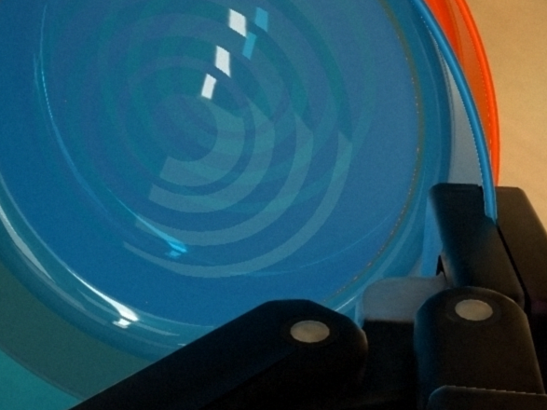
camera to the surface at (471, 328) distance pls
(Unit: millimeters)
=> 117mm
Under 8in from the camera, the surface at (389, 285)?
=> Yes
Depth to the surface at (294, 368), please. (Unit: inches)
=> 4.3in
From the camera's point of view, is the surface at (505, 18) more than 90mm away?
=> Yes
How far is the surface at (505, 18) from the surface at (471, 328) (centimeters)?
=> 11.9cm
